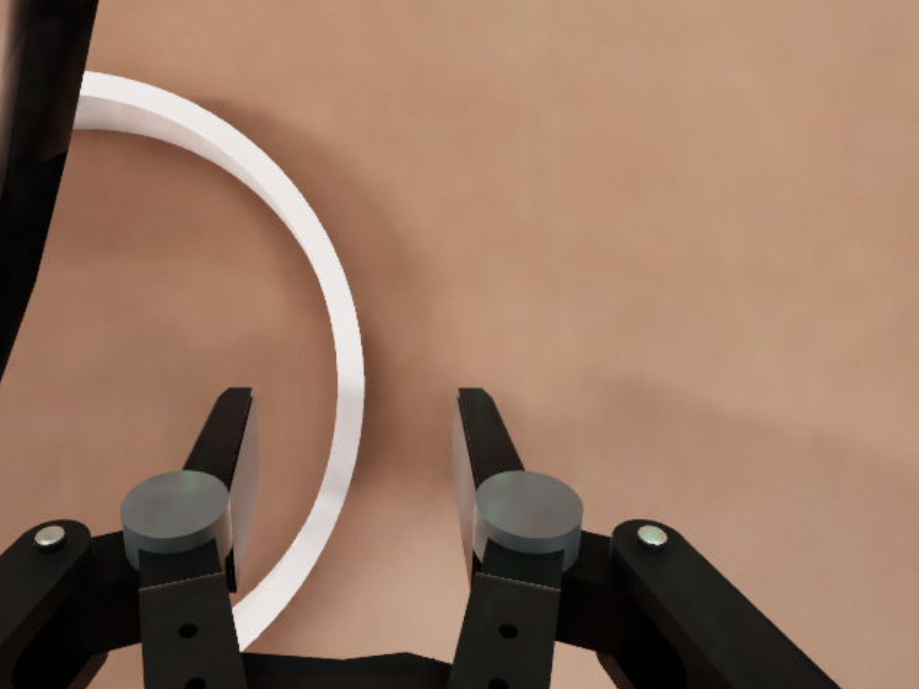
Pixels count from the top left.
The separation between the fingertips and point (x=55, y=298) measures 10 cm.
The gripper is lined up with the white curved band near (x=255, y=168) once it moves 3 cm to the left and 5 cm up.
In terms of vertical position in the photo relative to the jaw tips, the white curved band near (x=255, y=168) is further up.
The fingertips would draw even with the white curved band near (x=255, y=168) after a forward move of 4 cm.
